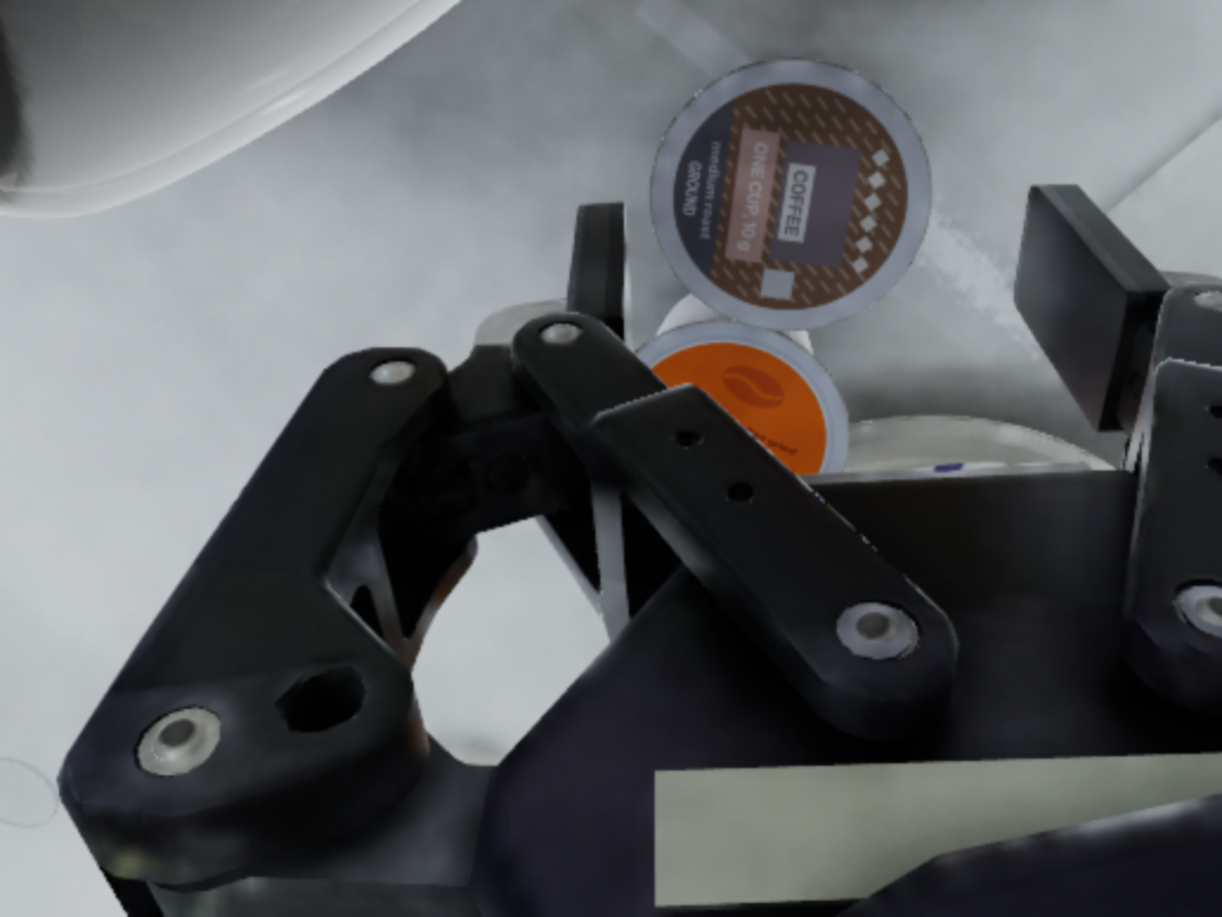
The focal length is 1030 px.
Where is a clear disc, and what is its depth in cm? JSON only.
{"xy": [34, 800], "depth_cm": 32.2}
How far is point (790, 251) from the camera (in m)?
0.190
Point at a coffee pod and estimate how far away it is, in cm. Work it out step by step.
Location: (821, 216)
Endpoints: (650, 193), (930, 193)
Size in the image = 930 − 650 = 280 px
Actual size ≈ 5.0 cm
Distance from the camera = focal length × actual size / size in the image = 1030 × 5.0 / 280 = 18.4 cm
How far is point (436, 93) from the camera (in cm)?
23.1
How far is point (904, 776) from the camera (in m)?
0.069
